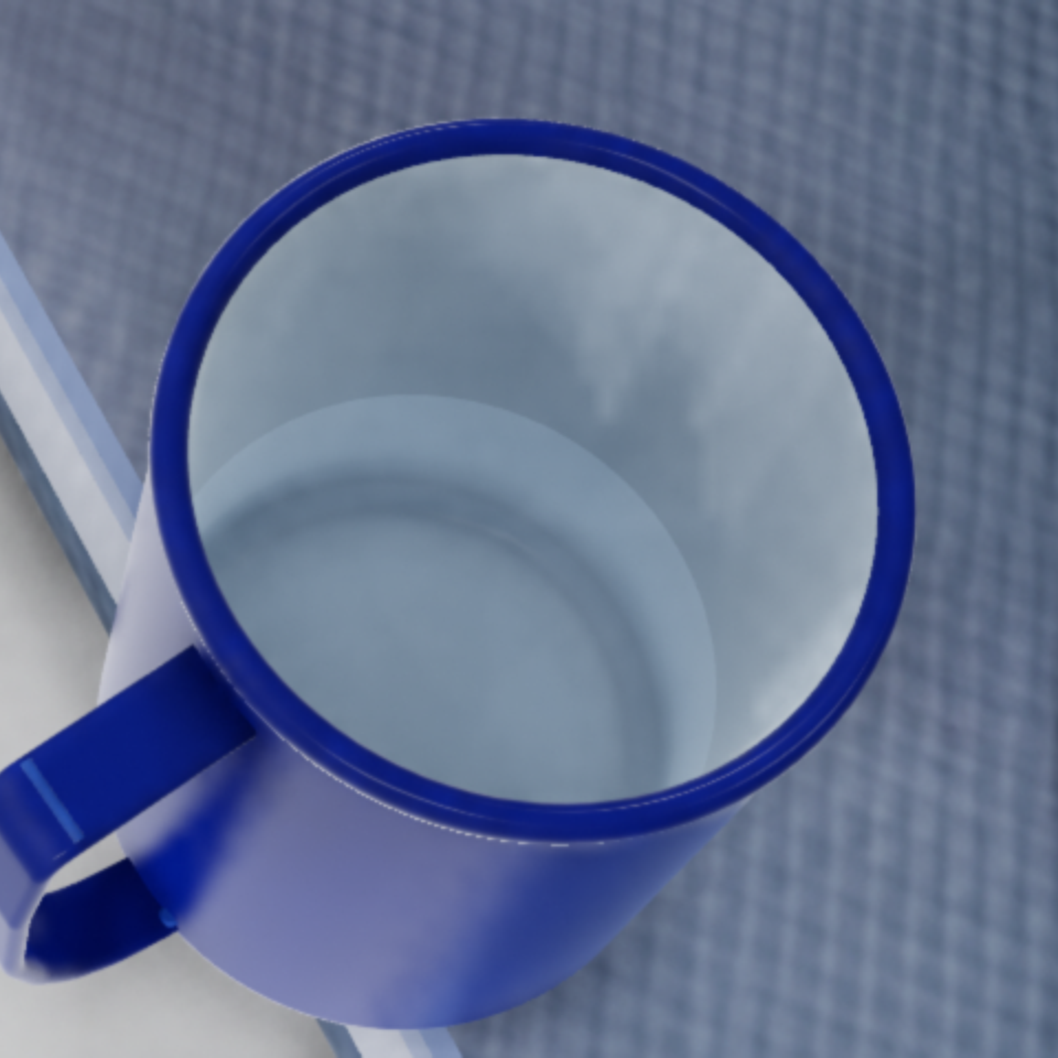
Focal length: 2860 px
Prompt: I'm curious how wide the blue cup near (472, 499) is. I need it in cm. Roughly is fine.
Response: 6

Prompt: the depth at the blue cup near (472, 499)? I need it in cm. Roughly is fine.
Response: 35

